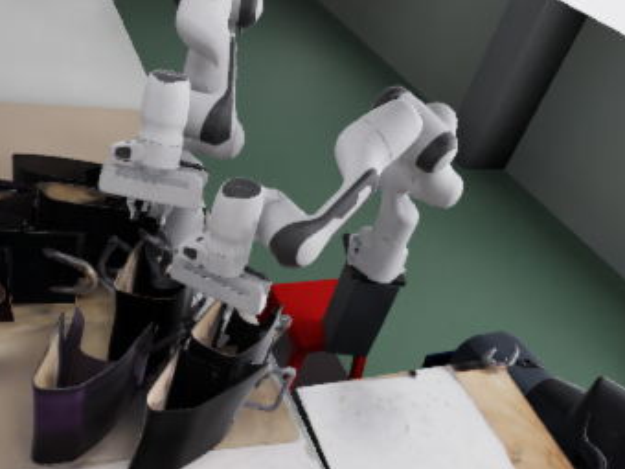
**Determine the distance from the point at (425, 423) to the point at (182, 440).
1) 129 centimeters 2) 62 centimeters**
2)

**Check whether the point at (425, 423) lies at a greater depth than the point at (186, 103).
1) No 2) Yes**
2)

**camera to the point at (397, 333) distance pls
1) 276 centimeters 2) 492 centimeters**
1)

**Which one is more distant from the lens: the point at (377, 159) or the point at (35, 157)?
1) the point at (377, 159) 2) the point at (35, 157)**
2)

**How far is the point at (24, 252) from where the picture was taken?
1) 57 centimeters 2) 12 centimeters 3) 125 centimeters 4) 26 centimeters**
3)

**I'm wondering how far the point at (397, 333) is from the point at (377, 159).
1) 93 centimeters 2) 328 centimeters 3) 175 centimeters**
3)

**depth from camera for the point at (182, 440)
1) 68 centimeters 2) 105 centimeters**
2)

